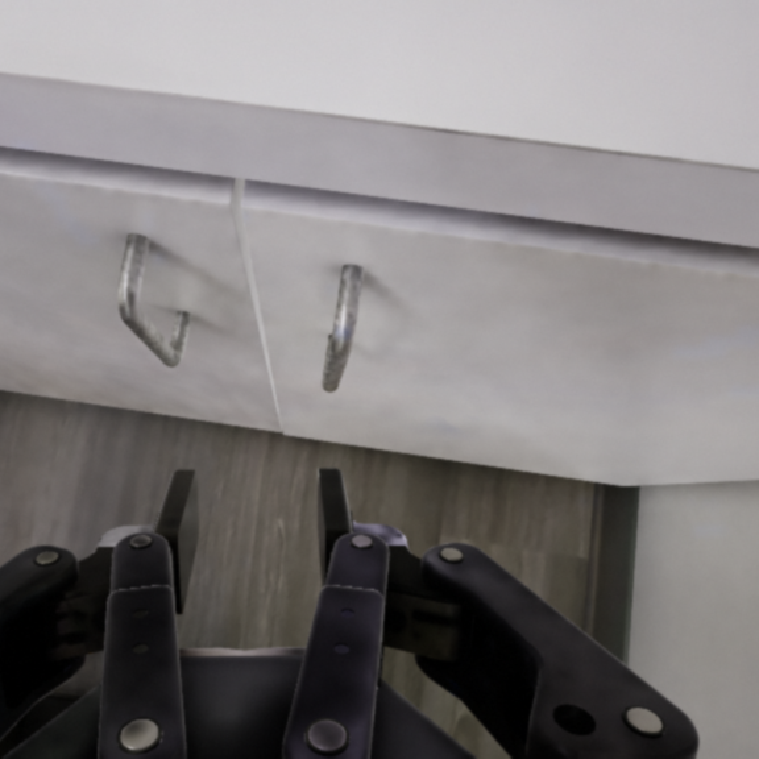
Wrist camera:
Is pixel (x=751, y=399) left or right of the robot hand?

Right

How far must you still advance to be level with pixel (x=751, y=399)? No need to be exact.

0.15 meters

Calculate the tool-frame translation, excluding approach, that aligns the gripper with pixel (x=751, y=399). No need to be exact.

Right 0.24 meters, then down 0.02 meters

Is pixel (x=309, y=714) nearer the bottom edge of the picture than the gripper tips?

Yes

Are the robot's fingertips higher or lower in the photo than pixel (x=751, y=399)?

Lower

